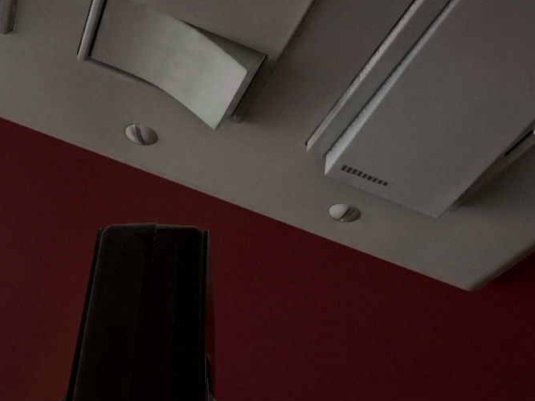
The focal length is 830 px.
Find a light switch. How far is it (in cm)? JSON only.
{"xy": [193, 68], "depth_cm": 14.5}
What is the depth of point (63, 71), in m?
0.157
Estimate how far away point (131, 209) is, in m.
0.206
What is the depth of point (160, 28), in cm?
14.2
